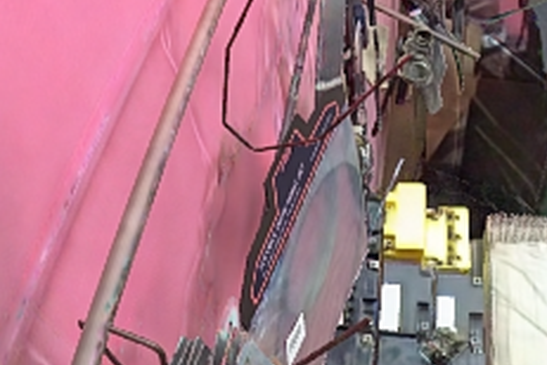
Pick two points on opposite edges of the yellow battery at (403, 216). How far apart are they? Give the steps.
True span ≈ 11.8 cm
Endpoints: (403, 185), (403, 265)
Apparent span = 265 - 185 = 80 px
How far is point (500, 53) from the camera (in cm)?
162.6
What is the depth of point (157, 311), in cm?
37.2
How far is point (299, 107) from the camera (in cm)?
73.8
